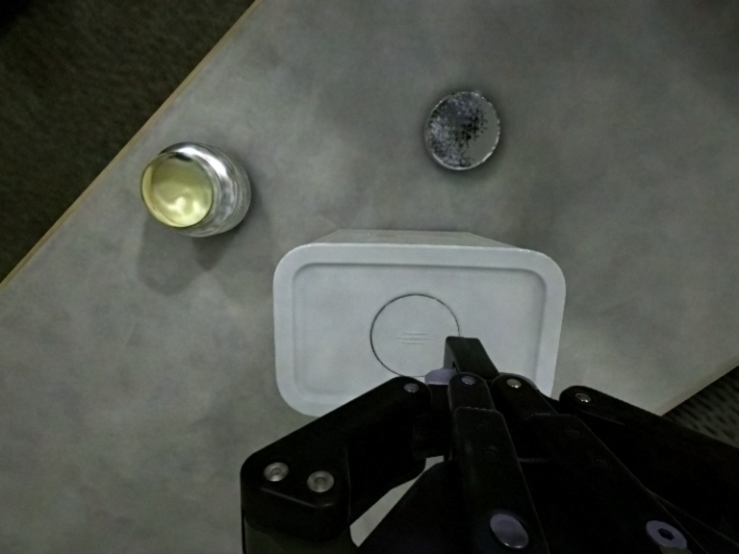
### How far would I have to move to get from the spot at pixel column 733, row 296 to the round silver lid at column 452, row 129 in a straight line? A rough figure will do. Tell me briefly.
About 31 centimetres.

### Where along the depth axis is the round silver lid at column 452, row 129, counting from the camera? A rough figure will do. Tell me briefly.
Approximately 33 centimetres.

### Guess how far the candle jar at column 183, row 183 is from the lens. A rough figure will do. Tell me briefly.
Depth: 32 centimetres.

